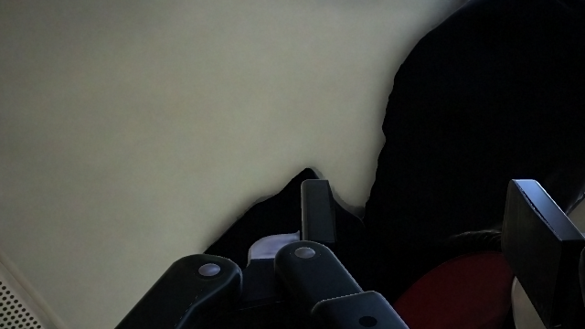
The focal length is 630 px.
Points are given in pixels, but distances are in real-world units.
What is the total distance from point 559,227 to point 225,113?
202 mm

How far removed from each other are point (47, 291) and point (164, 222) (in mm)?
62

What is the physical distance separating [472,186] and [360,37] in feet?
0.344

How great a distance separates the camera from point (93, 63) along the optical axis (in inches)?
10.72

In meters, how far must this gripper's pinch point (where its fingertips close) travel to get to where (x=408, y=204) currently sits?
0.196

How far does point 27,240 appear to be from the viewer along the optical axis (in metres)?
0.282

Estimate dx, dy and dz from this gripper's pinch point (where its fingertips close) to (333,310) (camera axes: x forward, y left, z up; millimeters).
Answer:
(-73, 27, -10)

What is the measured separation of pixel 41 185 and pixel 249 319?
0.190 m

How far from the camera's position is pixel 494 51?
356mm

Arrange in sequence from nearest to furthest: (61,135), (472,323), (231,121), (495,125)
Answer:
(61,135) < (231,121) < (495,125) < (472,323)

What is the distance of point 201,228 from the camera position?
32.9cm

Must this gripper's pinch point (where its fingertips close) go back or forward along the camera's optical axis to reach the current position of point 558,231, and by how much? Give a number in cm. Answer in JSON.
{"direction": "back", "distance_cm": 3.6}

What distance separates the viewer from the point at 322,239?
0.440 ft

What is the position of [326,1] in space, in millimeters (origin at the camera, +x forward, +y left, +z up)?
(324, -18, 84)

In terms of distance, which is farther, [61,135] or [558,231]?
[61,135]

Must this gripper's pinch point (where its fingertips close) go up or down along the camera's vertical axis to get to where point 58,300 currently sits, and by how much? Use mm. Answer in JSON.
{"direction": "down", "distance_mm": 52}

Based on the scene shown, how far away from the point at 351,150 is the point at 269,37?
8.8cm

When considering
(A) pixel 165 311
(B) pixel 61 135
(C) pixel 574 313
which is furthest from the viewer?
(B) pixel 61 135

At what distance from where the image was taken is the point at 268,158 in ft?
1.105

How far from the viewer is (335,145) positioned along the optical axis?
358 millimetres

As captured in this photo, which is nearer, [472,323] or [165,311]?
[165,311]

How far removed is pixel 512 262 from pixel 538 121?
213 mm

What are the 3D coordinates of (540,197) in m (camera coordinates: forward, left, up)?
(0.153, -0.060, -0.008)

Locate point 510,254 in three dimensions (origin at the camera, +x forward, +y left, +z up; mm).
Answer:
(165, -57, -24)

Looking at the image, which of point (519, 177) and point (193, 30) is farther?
point (519, 177)

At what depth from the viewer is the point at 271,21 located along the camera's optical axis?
311 millimetres

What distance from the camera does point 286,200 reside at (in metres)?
0.346
